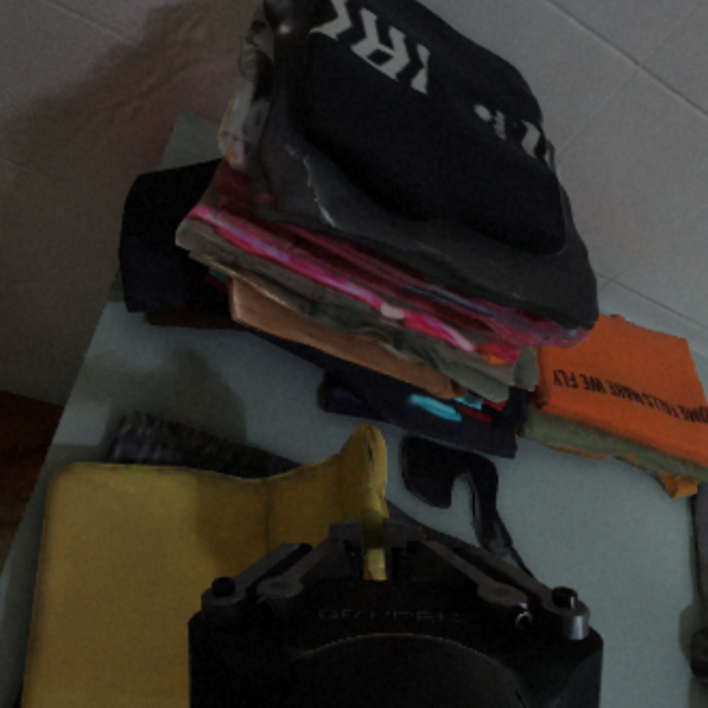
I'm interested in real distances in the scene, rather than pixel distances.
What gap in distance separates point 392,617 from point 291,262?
27.4cm

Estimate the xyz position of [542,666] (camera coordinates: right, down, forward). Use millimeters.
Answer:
(37, 63, 98)

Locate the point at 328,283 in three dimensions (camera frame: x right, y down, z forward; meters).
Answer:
(-0.021, -0.044, 0.359)

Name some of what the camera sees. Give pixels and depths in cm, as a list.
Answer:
- black bra (441, 471): 44.7 cm
- folded garment (214, 234): 33.2 cm

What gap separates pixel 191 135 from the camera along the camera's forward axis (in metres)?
0.538

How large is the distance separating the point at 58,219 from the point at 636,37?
0.662 m

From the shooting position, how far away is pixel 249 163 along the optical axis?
11.57 inches

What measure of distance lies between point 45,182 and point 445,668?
2.360 feet

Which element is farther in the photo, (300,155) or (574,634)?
(300,155)

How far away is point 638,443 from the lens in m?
0.555

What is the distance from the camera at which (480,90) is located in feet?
1.322

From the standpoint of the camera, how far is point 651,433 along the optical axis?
541 mm

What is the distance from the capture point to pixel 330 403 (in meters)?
0.418

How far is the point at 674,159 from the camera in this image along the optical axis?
0.600 metres

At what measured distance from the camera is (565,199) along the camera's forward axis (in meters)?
0.423

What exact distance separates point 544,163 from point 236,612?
14.98 inches
